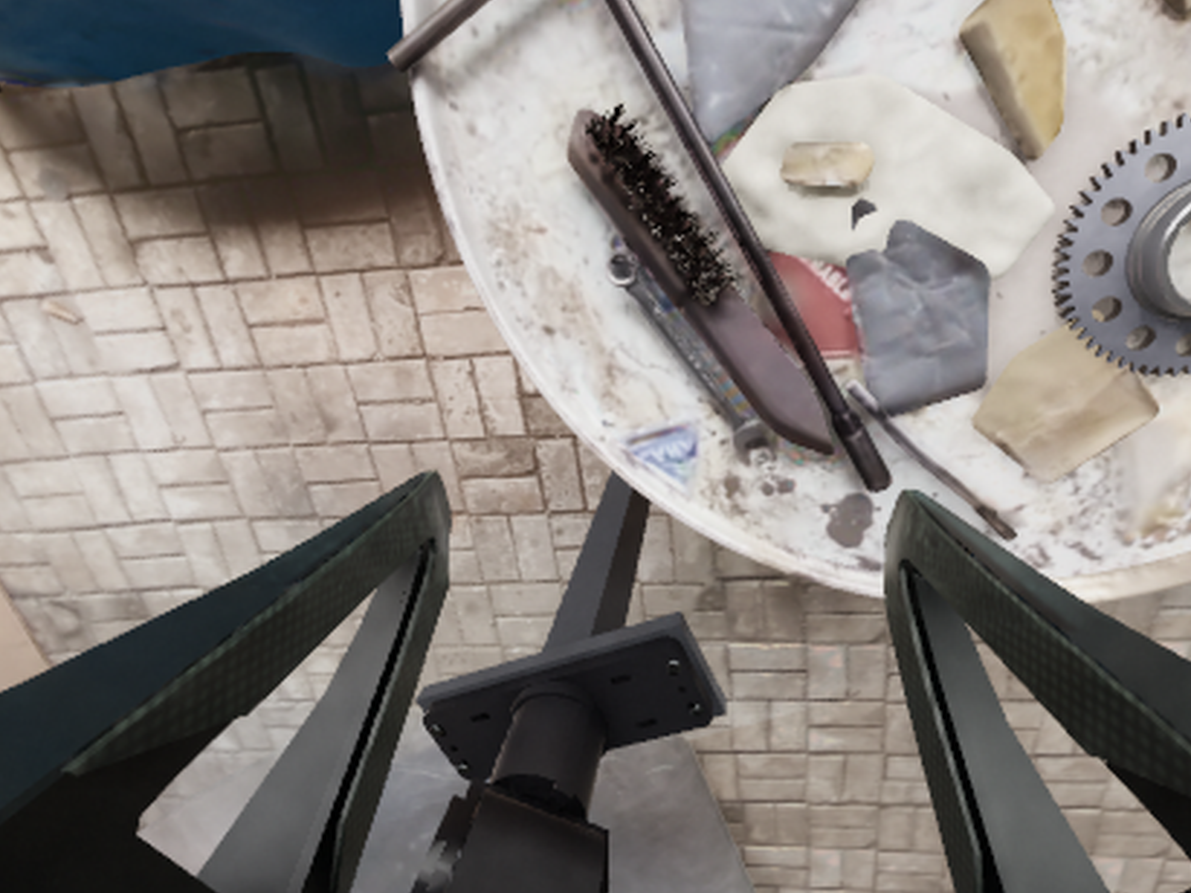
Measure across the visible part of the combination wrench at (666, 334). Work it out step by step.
True size ≈ 12.8 cm
Edge pixels: (608, 258), (753, 449)
Size in pixels = sqrt((753 - 608)^2 + (449 - 258)^2) = 240 px
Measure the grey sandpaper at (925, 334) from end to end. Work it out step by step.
True size ≈ 9.3 cm
Edge pixels: (911, 220), (934, 402)
Size in pixels = sqrt((934 - 911)^2 + (402 - 220)^2) = 183 px
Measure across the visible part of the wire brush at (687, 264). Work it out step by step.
True size ≈ 20.1 cm
Edge pixels: (581, 110), (816, 451)
Size in pixels = sqrt((816 - 581)^2 + (451 - 110)^2) = 414 px
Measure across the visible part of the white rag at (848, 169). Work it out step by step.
True size ≈ 14.1 cm
Edge pixels: (727, 158), (1039, 187)
Size in pixels = sqrt((1039 - 727)^2 + (187 - 158)^2) = 313 px
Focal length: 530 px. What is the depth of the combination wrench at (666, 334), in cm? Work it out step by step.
Depth = focal length * true size / size in pixels = 530 * 12.8 / 240 = 28.3 cm
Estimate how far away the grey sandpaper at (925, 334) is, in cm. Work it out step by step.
Depth = focal length * true size / size in pixels = 530 * 9.3 / 183 = 26.9 cm
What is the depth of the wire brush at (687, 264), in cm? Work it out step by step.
Depth = focal length * true size / size in pixels = 530 * 20.1 / 414 = 25.7 cm
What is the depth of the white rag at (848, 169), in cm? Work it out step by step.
Depth = focal length * true size / size in pixels = 530 * 14.1 / 313 = 23.9 cm
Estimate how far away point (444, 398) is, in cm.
126.0
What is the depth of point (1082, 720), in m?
0.054
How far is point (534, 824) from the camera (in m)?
0.258
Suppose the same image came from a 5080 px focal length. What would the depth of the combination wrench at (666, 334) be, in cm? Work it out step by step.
Depth = focal length * true size / size in pixels = 5080 * 12.8 / 240 = 270.9 cm
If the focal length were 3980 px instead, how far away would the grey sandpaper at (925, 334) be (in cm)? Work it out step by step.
Depth = focal length * true size / size in pixels = 3980 * 9.3 / 183 = 202.3 cm
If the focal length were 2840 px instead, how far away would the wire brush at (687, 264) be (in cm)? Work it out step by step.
Depth = focal length * true size / size in pixels = 2840 * 20.1 / 414 = 137.9 cm
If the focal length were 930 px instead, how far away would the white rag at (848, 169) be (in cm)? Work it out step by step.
Depth = focal length * true size / size in pixels = 930 * 14.1 / 313 = 41.9 cm
